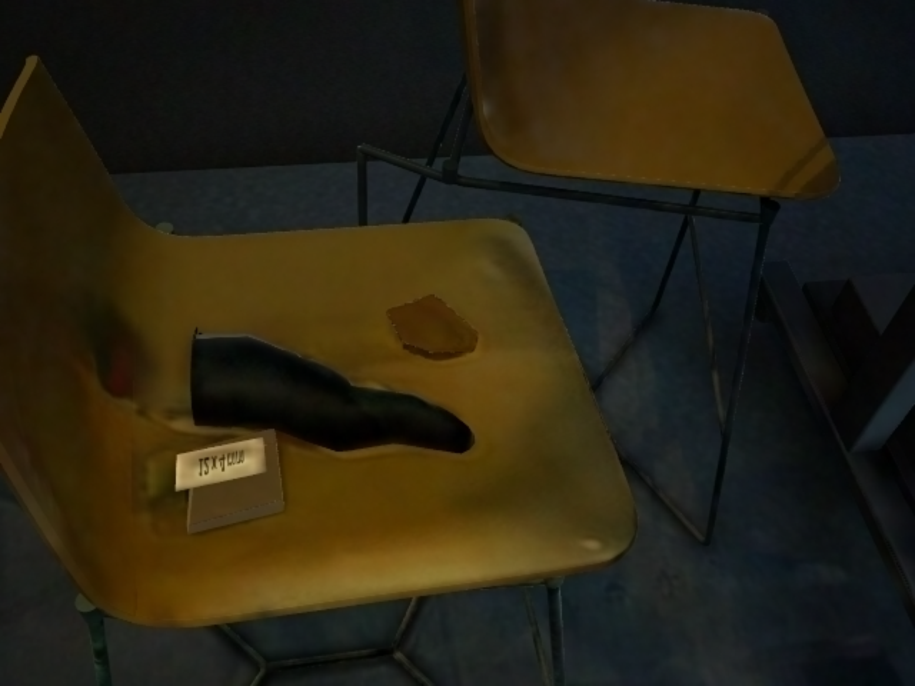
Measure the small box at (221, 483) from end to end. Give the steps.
Actual size ≈ 7.1 cm
Edge pixels: (189, 492), (280, 469)
Apparent size = √((280 - 189)² + (492 - 469)²) = 94 px
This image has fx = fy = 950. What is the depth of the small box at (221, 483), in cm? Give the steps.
Depth = focal length · actual size / apparent size = 950 · 7.1 / 94 = 71.8 cm
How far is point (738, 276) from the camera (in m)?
1.98
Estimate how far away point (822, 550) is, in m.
1.59
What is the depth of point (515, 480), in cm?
78.0
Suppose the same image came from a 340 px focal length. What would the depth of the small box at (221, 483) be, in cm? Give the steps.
Depth = focal length · actual size / apparent size = 340 · 7.1 / 94 = 25.7 cm
